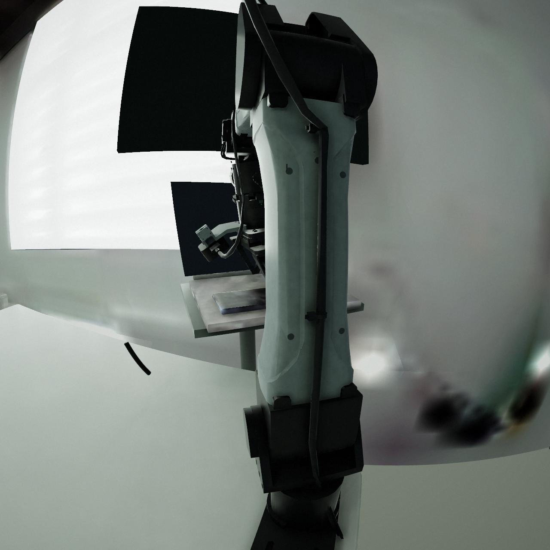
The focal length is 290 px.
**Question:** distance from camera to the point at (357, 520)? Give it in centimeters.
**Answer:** 20.4 cm

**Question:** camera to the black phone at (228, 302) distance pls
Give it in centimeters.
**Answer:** 45.9 cm

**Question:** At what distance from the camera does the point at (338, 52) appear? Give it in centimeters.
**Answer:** 14.4 cm

